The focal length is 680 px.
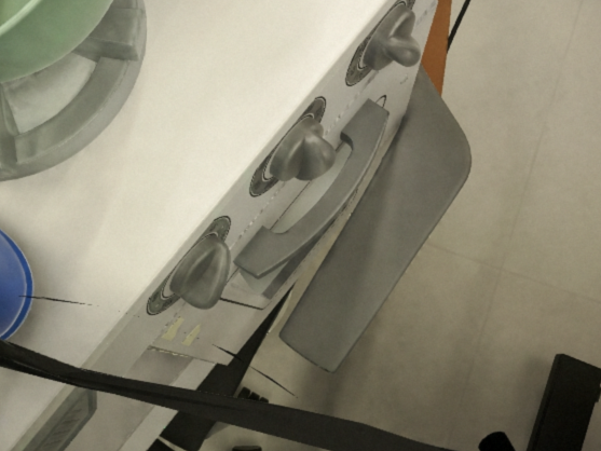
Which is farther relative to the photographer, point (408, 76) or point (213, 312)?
point (408, 76)

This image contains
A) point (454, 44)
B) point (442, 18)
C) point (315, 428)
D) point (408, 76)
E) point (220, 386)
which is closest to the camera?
point (315, 428)

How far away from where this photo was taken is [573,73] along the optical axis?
4.100 feet

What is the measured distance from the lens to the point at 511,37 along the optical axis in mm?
1268

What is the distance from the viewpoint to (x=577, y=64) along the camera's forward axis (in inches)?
49.38

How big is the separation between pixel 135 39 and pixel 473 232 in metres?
0.99

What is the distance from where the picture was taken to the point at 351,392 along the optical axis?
1.12 m

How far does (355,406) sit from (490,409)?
0.22 metres

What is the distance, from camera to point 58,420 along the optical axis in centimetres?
28.5

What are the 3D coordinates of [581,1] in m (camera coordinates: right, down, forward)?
(0.516, -0.412, 1.284)

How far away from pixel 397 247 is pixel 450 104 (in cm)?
78.5

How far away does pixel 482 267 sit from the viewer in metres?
1.17

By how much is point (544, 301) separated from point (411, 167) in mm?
718

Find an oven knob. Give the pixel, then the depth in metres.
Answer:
(300, 158), 0.324 metres

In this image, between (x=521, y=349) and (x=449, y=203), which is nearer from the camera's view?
(x=449, y=203)

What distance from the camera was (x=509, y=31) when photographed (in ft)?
4.17

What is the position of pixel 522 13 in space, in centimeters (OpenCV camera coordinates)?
(40.9, -39.1, 127.9)

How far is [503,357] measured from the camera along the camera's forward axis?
3.713ft
